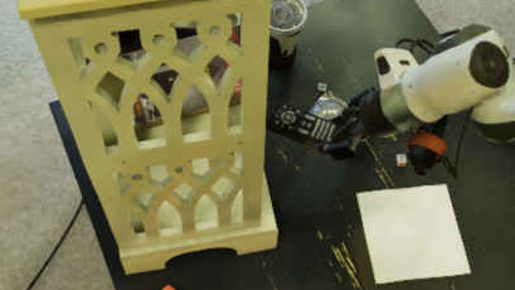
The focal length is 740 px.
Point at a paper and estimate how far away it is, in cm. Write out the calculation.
Pixel: (416, 213)
Endpoints: (403, 188), (423, 278)
Size in the image = sqrt((423 - 403)^2 + (278 - 188)^2) = 92 px
True size: about 16.5 cm
Distance from the camera = focal length * true size / size in the image = 740 * 16.5 / 92 = 132.7 cm
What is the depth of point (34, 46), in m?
2.03
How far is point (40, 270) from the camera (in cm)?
167.3
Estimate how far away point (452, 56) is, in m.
1.03
